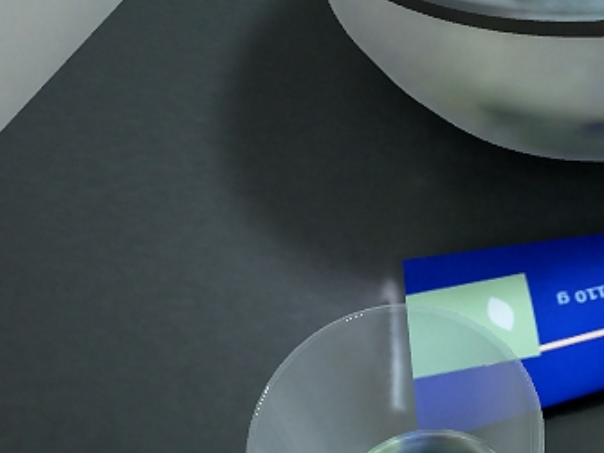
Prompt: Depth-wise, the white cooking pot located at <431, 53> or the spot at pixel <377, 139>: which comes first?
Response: The nearer one is the white cooking pot located at <431, 53>.

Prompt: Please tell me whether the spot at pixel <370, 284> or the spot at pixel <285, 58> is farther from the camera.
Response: That's the spot at pixel <285, 58>.

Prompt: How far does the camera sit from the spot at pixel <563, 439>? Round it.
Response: Its depth is about 0.32 metres.

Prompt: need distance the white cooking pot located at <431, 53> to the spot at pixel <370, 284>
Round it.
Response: That's roughly 0.10 metres.

